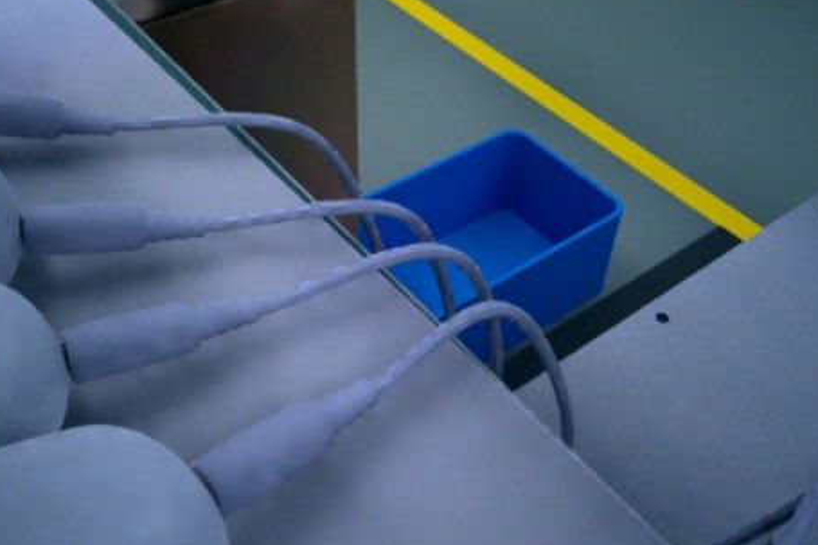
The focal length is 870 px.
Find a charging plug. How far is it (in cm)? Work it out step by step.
Position in the image: (231, 482)
Edge pixels: (275, 413), (306, 465)
Size in pixels = sqrt((306 - 275)**2 + (465 - 413)**2) = 61 px
True size ~ 1.0 cm
Distance from the camera = focal length * true size / size in pixels = 870 * 1.0 / 61 = 14.3 cm
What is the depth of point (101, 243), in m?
0.19
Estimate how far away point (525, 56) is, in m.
1.65
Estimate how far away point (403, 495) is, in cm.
15.7
